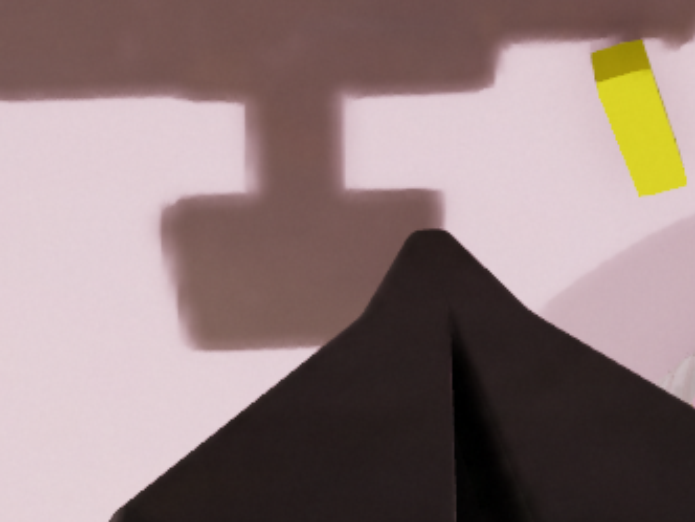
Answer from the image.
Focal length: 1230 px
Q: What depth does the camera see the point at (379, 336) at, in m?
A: 0.099 metres
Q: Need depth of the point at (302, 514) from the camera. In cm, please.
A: 6.8 centimetres
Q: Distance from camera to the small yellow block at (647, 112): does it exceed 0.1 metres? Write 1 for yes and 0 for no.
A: 1
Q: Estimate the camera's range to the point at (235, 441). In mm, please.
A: 79 millimetres
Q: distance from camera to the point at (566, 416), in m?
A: 0.082 metres
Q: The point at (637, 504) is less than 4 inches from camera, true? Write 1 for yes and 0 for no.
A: 1
